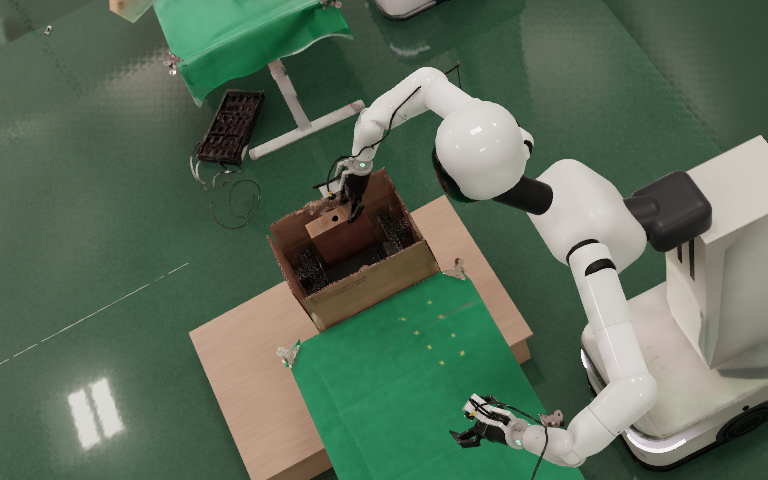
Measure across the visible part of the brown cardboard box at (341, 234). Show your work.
True span ≈ 18.0 cm
Edges: (317, 247), (368, 220)
Span in the image = √((368 - 317)² + (247 - 220)²) = 58 px
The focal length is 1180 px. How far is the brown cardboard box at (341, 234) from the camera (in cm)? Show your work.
Distance from the camera = focal length · true span / span in the image = 1180 · 18.0 / 58 = 366.2 cm
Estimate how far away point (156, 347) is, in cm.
456.1
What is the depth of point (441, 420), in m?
3.329
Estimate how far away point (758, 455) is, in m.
3.812
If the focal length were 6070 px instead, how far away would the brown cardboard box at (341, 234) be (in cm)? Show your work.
Distance from the camera = focal length · true span / span in the image = 6070 · 18.0 / 58 = 1883.8 cm
